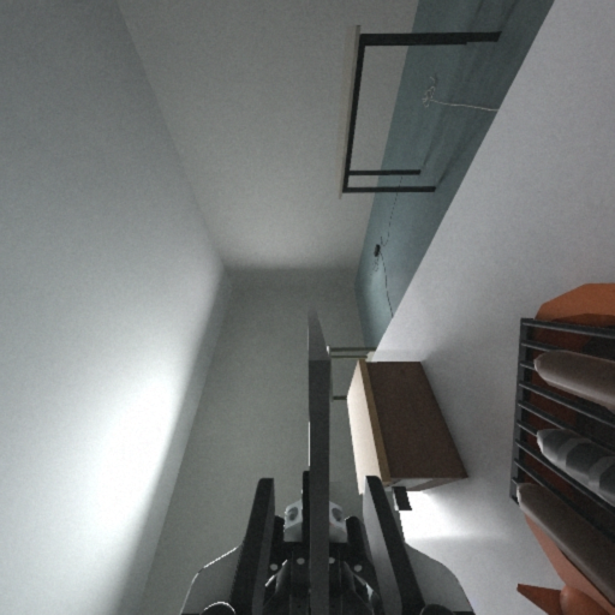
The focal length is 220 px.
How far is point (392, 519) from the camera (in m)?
0.075
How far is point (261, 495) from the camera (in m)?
0.084
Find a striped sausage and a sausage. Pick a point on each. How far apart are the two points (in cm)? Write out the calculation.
Striped sausage: pixel (598, 467), depth ~ 11.0 cm
Sausage: pixel (590, 386), depth ~ 11.1 cm
Difference in the image plane ~ 4.1 cm
Depth difference = 11.1 - 11.0 = 0.1 cm
Straight-line distance = sqrt(difference in the image plane**2 + depth difference**2) = sqrt(4.1**2 + 0.1**2) = 4.1 cm
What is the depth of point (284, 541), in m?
0.149
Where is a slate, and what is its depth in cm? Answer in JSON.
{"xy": [317, 415], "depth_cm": 6.8}
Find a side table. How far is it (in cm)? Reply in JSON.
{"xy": [347, 126], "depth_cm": 132.9}
